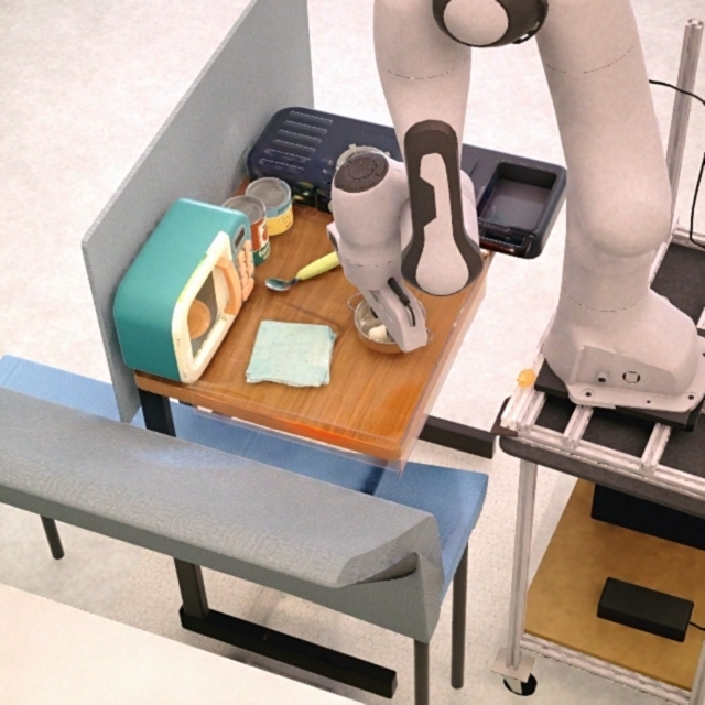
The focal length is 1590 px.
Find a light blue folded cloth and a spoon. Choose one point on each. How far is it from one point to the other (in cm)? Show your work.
Light blue folded cloth: pixel (302, 344), depth ≈ 218.5 cm
Spoon: pixel (313, 267), depth ≈ 227.4 cm
Difference in the image plane ≈ 11.2 cm
Depth difference = 227.4 − 218.5 = 8.9 cm
Straight-line distance = √(difference in the image plane² + depth difference²) = √(11.2² + 8.9²) = 14.3 cm
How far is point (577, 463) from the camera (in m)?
2.087
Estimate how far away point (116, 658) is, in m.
1.839
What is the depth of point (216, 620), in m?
2.650
